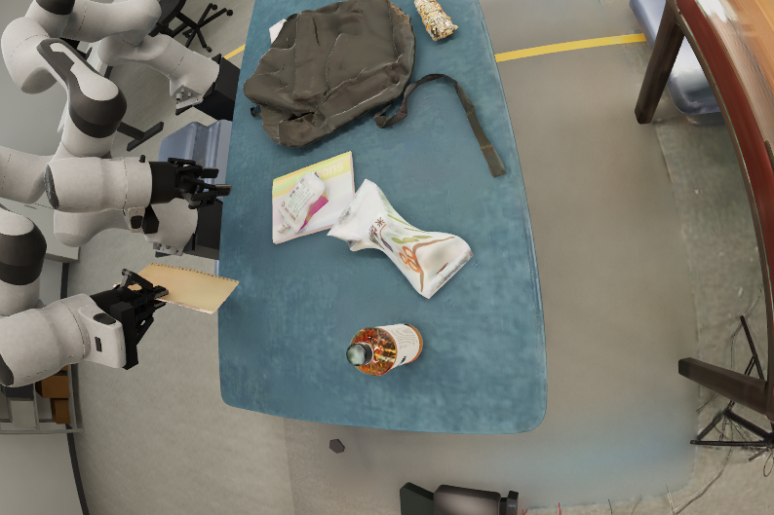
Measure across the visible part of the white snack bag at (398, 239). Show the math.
Physical size: about 21.4 cm
Edge pixels: (346, 206), (453, 274)
Size in pixels = sqrt((453 - 346)^2 + (274 - 206)^2) = 127 px
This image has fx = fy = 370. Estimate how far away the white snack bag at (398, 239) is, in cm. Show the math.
Depth = focal length * physical size / size in pixels = 370 * 21.4 / 127 = 62.3 cm
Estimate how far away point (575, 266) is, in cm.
117.4
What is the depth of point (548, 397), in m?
1.096
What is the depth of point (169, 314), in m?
2.027
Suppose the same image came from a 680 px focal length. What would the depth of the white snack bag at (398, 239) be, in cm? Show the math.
Depth = focal length * physical size / size in pixels = 680 * 21.4 / 127 = 114.6 cm
